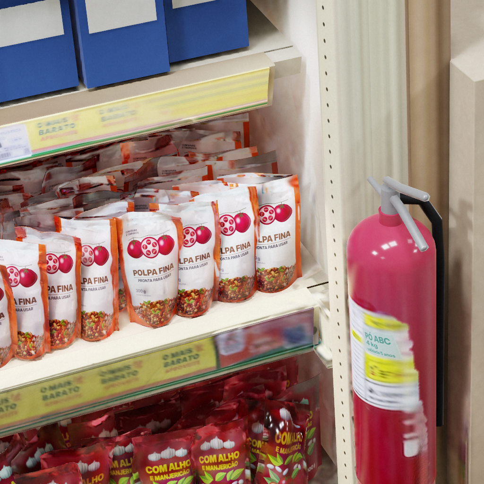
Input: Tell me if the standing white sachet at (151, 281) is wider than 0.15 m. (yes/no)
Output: no
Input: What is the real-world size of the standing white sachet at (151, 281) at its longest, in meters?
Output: roughly 0.17 m
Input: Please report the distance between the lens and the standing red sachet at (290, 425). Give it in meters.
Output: roughly 2.60 m
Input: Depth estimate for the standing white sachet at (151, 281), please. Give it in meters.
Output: roughly 2.45 m
